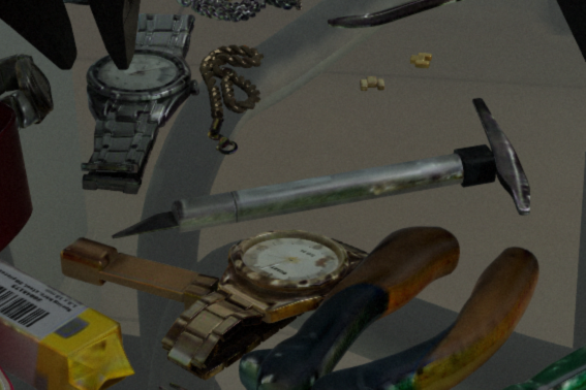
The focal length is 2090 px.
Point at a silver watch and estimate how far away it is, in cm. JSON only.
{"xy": [153, 64], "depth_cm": 90.6}
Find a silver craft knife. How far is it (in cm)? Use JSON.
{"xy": [192, 209], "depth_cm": 81.8}
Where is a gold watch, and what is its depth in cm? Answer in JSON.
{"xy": [282, 261], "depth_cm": 77.1}
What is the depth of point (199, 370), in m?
0.74
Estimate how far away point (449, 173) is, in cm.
84.3
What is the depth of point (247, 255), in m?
0.78
